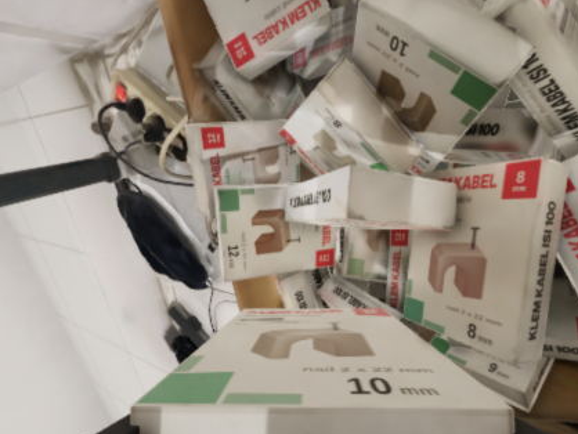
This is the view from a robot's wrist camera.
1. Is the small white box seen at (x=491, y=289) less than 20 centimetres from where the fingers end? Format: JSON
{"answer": true}
